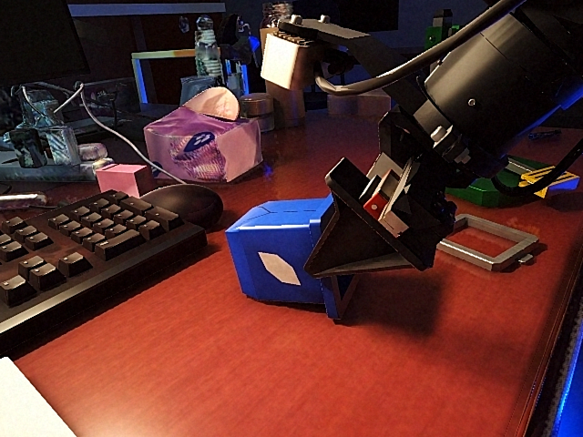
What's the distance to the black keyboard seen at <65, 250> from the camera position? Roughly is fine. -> 33 cm
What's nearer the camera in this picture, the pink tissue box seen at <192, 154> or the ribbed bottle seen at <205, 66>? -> the pink tissue box
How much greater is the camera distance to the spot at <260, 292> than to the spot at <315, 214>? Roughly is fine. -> 4 cm
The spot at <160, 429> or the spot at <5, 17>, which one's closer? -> the spot at <160, 429>
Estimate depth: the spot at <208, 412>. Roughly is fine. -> 21 cm
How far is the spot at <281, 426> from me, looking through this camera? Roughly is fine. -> 19 cm
